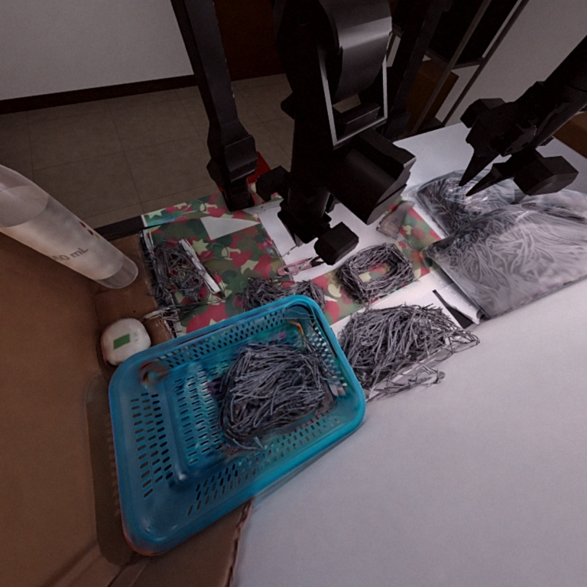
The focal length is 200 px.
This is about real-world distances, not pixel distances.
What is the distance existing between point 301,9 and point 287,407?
39.9 cm

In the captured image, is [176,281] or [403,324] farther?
[176,281]

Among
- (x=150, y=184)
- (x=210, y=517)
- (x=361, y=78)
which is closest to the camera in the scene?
(x=361, y=78)

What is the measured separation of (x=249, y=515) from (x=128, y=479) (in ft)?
0.445

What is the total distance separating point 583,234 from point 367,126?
0.477 meters

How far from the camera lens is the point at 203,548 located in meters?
0.175

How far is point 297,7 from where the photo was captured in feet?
0.428

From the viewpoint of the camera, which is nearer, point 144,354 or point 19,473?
point 19,473

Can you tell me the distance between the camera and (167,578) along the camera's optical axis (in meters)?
0.160

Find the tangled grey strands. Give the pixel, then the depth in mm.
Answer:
(165, 248), 407 mm

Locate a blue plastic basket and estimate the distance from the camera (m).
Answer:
(165, 504), 0.233 m

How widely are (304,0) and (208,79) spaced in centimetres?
21.8

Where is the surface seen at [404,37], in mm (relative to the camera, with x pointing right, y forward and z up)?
(187, 331, 432)

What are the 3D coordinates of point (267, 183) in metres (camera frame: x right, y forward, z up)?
(-0.040, 0.304, 0.170)

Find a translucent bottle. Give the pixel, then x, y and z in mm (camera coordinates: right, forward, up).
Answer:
(64, 241), at (-291, 250, 67)

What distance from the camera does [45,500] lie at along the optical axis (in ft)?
0.591

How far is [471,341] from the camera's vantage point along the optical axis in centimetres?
33.6

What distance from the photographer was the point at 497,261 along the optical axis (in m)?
0.365

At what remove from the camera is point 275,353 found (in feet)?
1.121

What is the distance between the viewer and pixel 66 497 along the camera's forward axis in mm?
195
